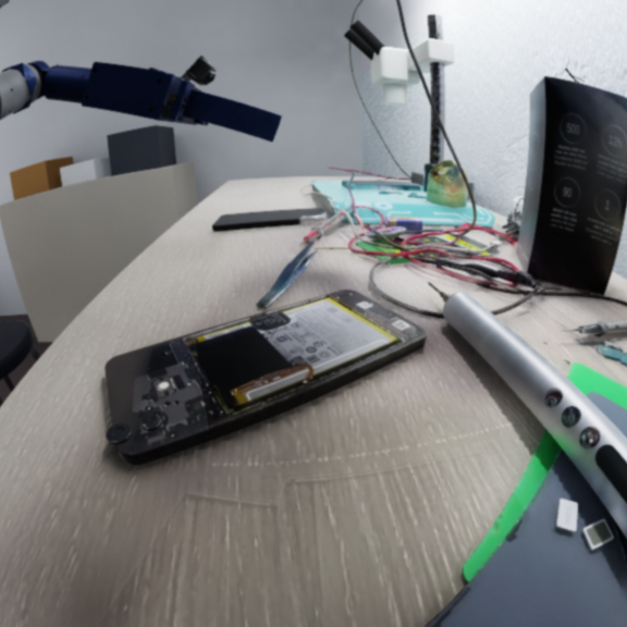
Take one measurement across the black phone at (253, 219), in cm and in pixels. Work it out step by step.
True size ≈ 15.1 cm
Opposite edges: (213, 223), (326, 214)
Size in pixels = √((326 - 213)² + (223 - 214)²) = 113 px
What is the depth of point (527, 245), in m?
0.27
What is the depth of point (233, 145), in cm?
151.3
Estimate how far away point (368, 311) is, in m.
0.20
